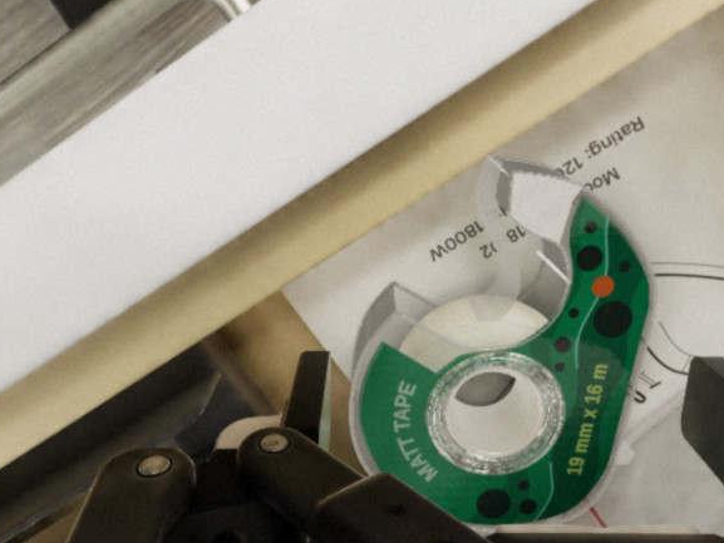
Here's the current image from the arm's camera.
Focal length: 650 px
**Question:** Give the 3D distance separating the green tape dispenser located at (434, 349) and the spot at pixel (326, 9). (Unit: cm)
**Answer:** 10.6

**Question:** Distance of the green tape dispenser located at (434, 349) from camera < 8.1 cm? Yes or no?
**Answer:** no

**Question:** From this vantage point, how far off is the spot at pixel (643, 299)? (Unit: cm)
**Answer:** 15.5

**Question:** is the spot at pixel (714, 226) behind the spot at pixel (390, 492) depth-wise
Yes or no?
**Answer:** yes

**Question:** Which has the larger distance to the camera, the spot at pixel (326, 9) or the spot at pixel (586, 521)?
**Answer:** spot at pixel (586, 521)

